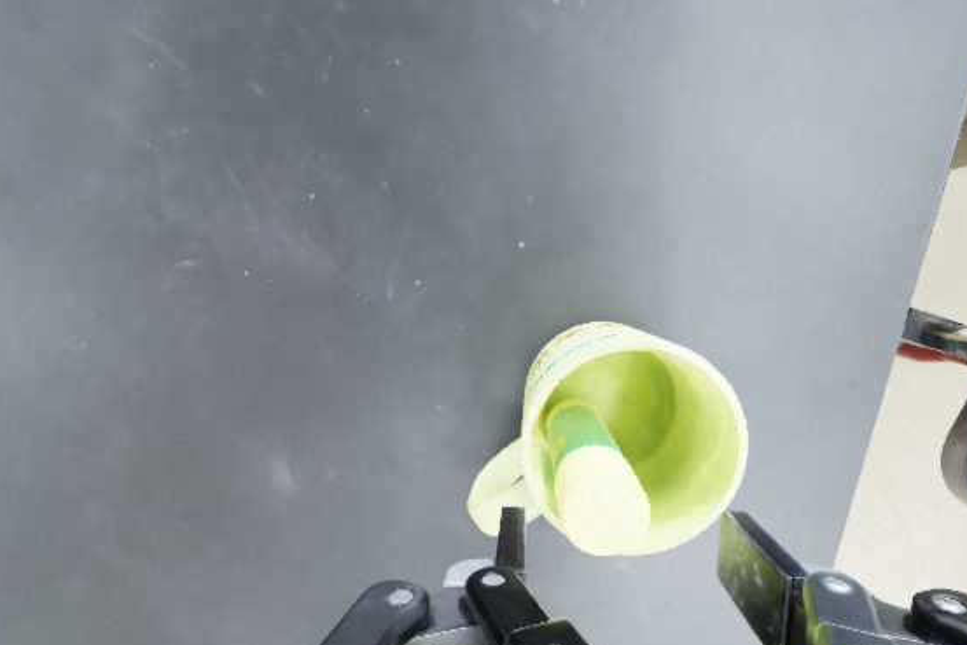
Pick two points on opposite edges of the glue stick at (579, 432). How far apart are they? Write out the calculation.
Physical span ≈ 2.7 cm
Opposite edges: (549, 443), (604, 423)
Span in the image = √((604 - 549)² + (443 - 423)²) = 59 px
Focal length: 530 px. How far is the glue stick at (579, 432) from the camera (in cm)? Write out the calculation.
Distance = focal length × physical span / span in the image = 530 × 2.7 / 59 = 24.3 cm
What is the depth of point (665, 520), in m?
0.219
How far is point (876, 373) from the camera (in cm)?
29.1
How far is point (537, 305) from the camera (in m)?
0.290
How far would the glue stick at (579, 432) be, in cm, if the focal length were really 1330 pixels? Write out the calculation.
Distance = focal length × physical span / span in the image = 1330 × 2.7 / 59 = 60.9 cm
